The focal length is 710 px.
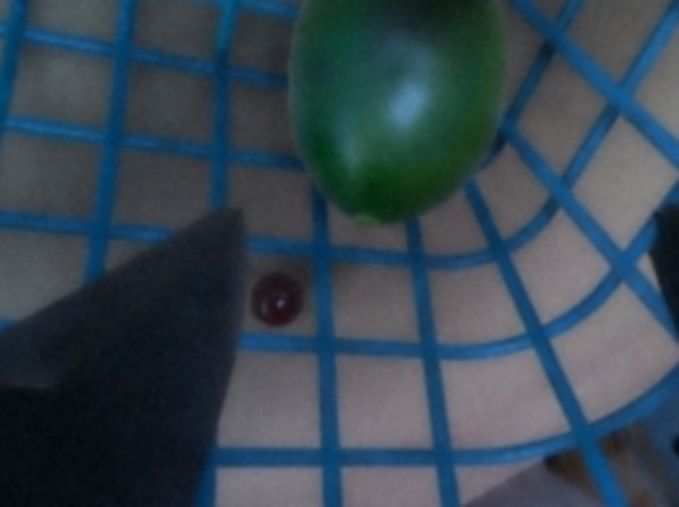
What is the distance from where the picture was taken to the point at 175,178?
25.4 cm

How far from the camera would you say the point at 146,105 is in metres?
0.231

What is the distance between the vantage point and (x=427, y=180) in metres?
0.169

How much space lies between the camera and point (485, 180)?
276 millimetres

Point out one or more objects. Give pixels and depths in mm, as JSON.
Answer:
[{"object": "cherry", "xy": [284, 305], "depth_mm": 279}, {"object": "green fruit", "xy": [383, 149], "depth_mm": 163}]

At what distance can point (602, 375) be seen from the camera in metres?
0.394

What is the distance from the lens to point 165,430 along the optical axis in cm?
8.0

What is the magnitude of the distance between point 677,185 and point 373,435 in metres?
0.276

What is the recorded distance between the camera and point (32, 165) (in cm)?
24.1

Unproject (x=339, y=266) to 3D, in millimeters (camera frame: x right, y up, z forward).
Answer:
(1, -4, 299)

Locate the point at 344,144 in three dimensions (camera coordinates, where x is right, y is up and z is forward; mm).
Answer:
(2, 26, 165)

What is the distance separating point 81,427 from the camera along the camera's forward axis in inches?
2.47
